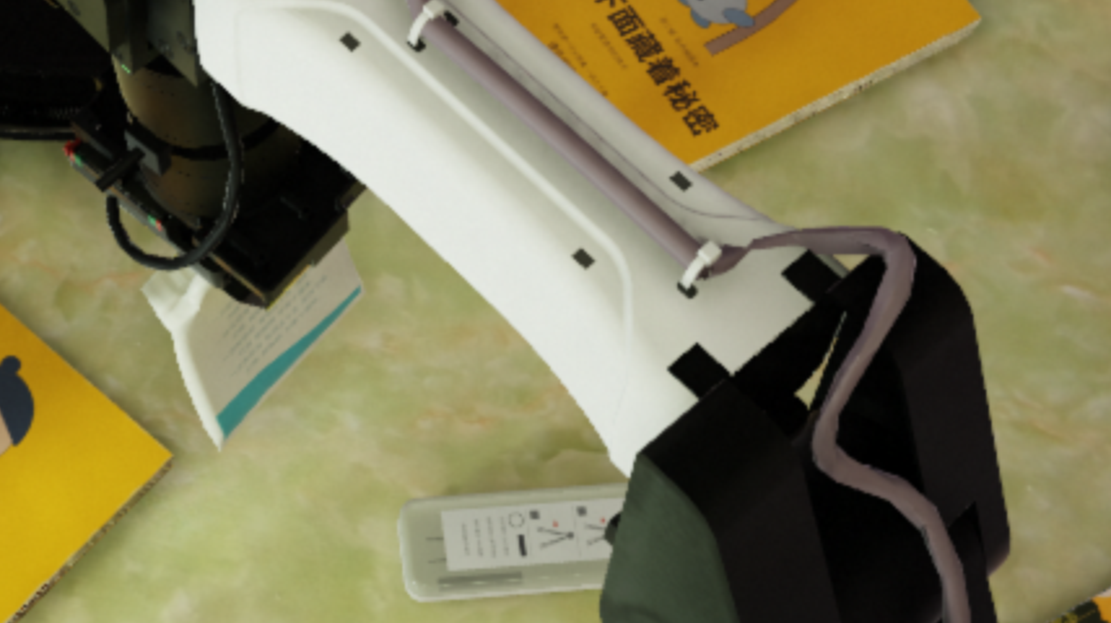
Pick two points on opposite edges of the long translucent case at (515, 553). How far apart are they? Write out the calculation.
Real size ≈ 4.3 cm
Opposite edges: (511, 490), (519, 594)
Size in the image = √((519 - 511)² + (594 - 490)²) = 104 px
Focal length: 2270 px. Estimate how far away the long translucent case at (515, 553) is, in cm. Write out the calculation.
Depth = focal length · real size / size in the image = 2270 · 4.3 / 104 = 93.9 cm
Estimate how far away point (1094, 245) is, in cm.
104.2
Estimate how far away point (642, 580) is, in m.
0.564
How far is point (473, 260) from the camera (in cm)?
58.6
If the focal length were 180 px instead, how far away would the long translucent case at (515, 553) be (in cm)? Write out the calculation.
Depth = focal length · real size / size in the image = 180 · 4.3 / 104 = 7.4 cm
